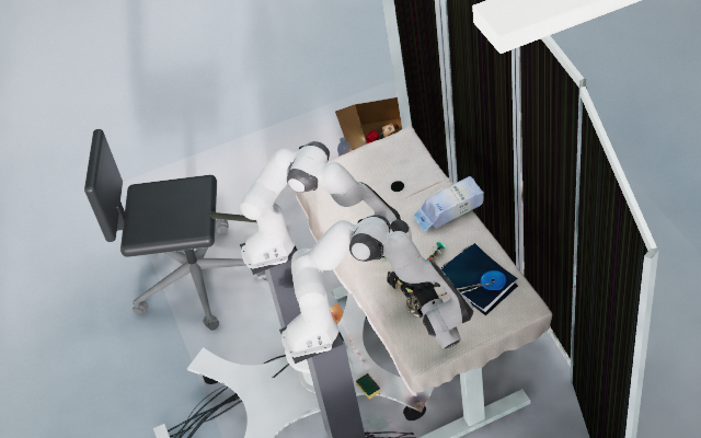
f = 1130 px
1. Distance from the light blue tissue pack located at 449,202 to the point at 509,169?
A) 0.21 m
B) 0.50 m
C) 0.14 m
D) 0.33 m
D)
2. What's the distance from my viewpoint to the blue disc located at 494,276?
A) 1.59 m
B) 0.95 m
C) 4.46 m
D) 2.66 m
C)
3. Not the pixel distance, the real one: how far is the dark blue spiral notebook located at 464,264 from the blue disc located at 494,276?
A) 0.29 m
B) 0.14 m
B)
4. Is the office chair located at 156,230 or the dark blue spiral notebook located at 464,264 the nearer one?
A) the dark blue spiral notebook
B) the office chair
A)
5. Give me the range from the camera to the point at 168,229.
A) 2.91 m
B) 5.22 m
B)
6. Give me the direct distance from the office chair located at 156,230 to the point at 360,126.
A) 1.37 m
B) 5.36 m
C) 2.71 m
A)
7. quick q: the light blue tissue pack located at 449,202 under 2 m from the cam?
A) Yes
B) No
B)
